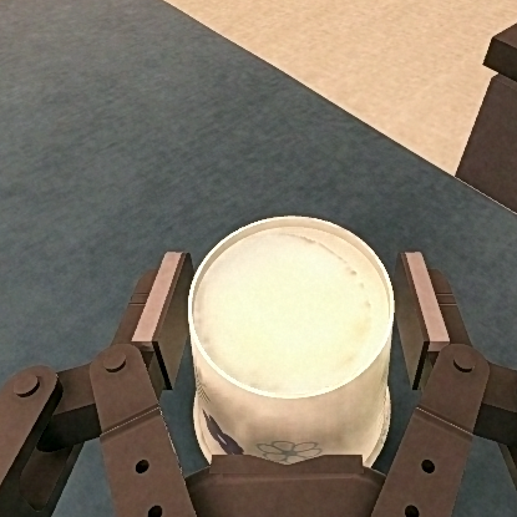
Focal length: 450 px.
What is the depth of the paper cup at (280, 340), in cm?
11.0
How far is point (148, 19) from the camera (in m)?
0.40
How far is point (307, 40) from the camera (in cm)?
183.3
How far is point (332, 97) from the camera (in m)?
1.59
